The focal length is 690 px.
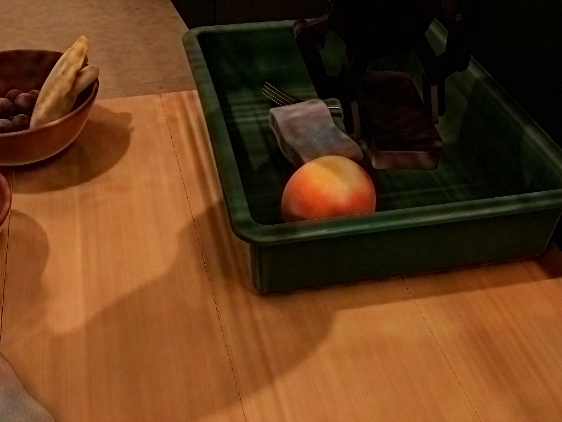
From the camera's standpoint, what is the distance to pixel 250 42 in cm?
72.4

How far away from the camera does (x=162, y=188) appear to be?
0.633 metres

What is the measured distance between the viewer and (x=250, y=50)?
730mm

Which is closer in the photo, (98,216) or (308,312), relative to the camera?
(308,312)

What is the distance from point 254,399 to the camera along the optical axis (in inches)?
18.11

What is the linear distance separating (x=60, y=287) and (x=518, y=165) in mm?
392

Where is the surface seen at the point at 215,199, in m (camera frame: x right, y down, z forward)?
(-0.059, -0.011, 0.623)

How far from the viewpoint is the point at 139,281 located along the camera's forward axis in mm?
542

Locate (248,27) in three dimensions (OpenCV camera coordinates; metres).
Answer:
(-0.034, -0.190, 0.717)

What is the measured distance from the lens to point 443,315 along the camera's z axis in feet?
1.711

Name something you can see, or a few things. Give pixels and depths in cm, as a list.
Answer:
- steel fork [279, 101]: 73.8 cm

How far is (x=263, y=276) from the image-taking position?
510 mm

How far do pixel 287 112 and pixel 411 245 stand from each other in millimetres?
229

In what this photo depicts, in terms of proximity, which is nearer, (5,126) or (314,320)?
(314,320)

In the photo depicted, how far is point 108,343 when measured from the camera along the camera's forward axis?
49.4 cm

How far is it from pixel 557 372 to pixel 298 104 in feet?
1.173

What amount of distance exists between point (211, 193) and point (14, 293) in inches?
7.50
